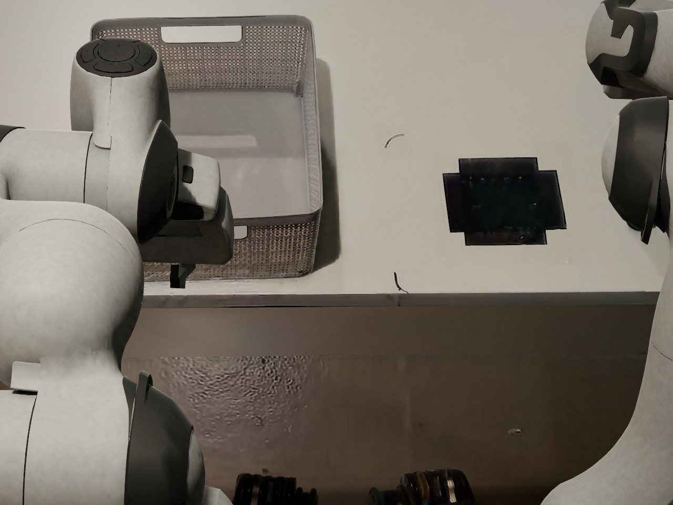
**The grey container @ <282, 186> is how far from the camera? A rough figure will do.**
around 7 ft

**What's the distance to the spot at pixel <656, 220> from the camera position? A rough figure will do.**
around 5 ft

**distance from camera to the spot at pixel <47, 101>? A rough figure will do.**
around 8 ft

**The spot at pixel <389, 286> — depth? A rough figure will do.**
around 7 ft

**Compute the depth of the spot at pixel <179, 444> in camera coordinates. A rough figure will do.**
around 4 ft

